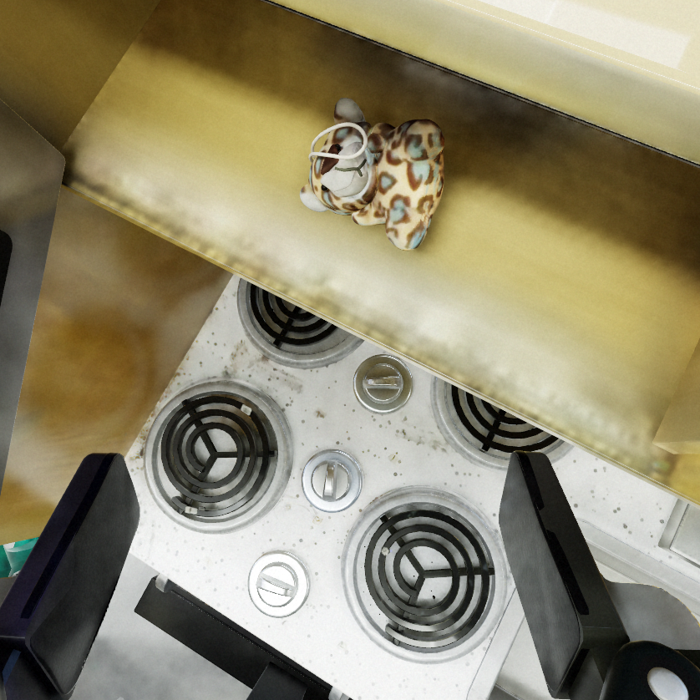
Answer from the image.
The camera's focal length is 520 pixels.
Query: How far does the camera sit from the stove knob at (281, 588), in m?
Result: around 0.419 m
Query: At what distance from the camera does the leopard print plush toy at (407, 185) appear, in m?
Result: around 0.209 m
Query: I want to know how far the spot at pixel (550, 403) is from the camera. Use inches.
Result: around 8.4 in
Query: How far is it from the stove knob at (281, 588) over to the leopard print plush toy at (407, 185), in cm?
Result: around 34.2 cm
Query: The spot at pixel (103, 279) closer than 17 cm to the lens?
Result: no
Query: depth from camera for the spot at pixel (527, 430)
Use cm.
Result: around 43.6 cm
